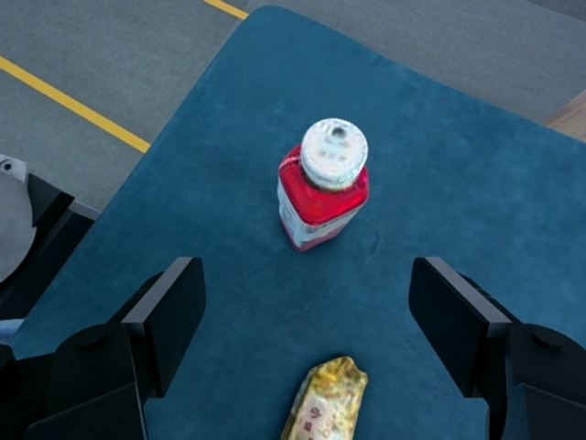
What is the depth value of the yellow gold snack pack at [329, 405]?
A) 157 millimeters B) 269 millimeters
B
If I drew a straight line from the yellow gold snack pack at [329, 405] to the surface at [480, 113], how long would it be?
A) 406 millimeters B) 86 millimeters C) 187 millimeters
A
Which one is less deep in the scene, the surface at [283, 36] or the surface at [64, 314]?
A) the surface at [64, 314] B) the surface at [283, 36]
A
